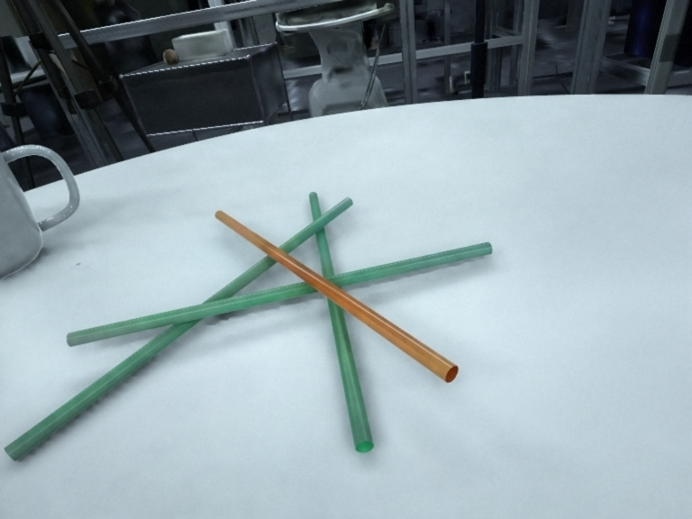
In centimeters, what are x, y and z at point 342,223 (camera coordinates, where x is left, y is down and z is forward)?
(0.3, -2.8, 32.2)

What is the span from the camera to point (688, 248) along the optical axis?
0.236 metres

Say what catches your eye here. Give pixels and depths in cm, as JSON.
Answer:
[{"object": "orange tube", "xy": [436, 360], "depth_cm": 15.9}, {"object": "green stick", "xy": [77, 401], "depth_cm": 19.6}, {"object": "white cup", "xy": [20, 251], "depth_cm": 32.9}, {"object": "green tube", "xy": [98, 335], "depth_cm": 22.0}]

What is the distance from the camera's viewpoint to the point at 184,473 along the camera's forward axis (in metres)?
0.166

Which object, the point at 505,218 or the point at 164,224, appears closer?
the point at 505,218

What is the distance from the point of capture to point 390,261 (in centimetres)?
26.9

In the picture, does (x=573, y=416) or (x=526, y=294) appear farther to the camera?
(x=526, y=294)

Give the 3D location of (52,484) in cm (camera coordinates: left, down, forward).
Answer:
(12.3, 9.4, 17.0)

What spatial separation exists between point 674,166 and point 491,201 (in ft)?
0.489

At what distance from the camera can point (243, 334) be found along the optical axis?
0.756ft

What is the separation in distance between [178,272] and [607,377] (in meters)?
0.268

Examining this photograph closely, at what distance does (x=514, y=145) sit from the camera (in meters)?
0.405

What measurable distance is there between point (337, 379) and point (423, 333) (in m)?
0.051

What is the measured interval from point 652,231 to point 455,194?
0.445 ft

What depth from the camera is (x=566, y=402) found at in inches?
6.57

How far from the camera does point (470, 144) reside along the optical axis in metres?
0.425

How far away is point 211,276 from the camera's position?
28.7cm

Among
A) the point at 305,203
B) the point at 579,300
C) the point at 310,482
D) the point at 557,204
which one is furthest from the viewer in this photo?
the point at 305,203
